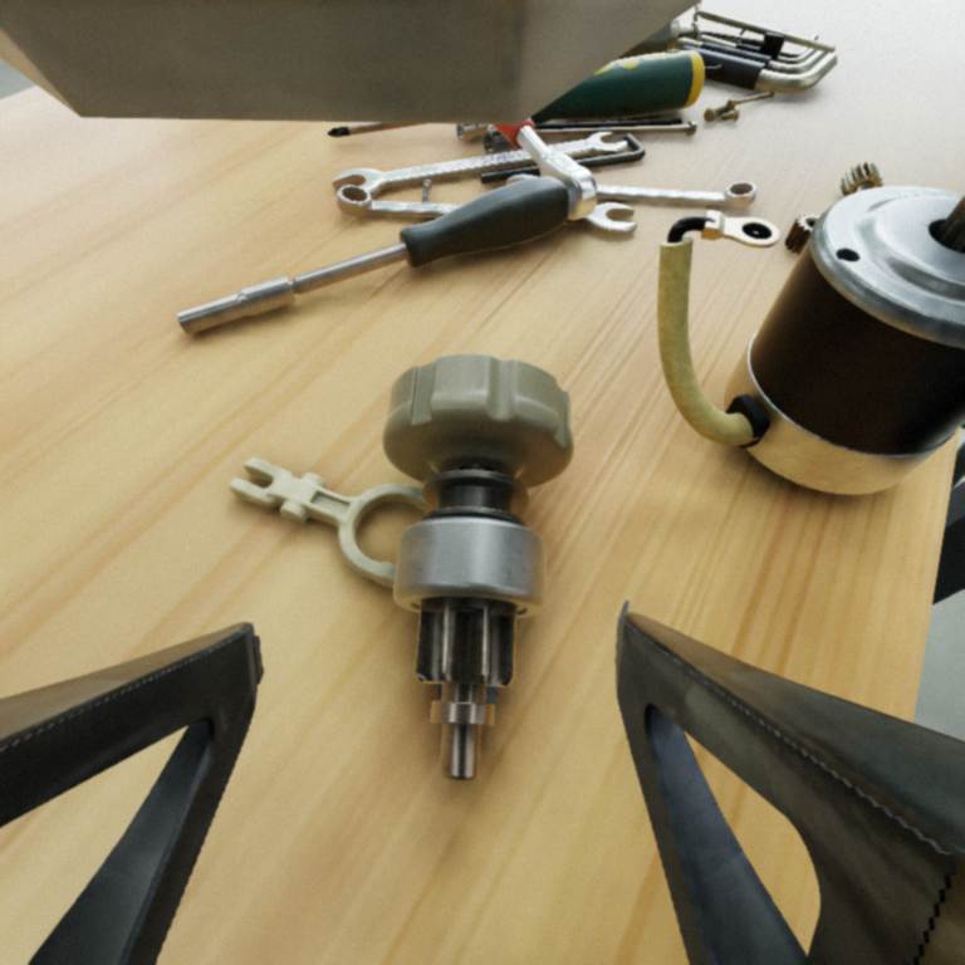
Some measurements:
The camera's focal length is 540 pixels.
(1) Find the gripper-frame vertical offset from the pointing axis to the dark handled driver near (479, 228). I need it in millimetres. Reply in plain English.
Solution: The TCP, moving up or down in the gripper's frame to center on the dark handled driver near (479, 228), needs to go 97 millimetres up.
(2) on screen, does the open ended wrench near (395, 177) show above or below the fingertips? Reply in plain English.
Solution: In the photo, the open ended wrench near (395, 177) is above the fingertips.
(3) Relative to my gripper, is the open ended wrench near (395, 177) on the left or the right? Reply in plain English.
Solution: To center on the open ended wrench near (395, 177), the arm must translate left.
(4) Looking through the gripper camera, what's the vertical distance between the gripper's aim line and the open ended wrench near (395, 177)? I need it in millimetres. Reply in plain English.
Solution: Aligning the fingers with the open ended wrench near (395, 177), as seen in the wrist camera, takes a vertical move of 132 millimetres up.
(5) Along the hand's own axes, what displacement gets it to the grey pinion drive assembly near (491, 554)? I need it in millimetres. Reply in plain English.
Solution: In the end effector's own frame, reaching the grey pinion drive assembly near (491, 554) takes a move of 11 millimetres right, 3 millimetres up and 34 millimetres forward.
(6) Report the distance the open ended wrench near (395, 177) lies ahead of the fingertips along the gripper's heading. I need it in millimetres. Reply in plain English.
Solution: The approach depth from the fingertips to the open ended wrench near (395, 177) is about 260 millimetres.
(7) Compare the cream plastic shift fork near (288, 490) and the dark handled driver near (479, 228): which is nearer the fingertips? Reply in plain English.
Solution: Of the two candidates, the cream plastic shift fork near (288, 490) and the dark handled driver near (479, 228), the one nearest the TCP is the cream plastic shift fork.
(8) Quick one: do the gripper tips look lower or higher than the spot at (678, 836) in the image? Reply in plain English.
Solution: The gripper tips are higher in the image.
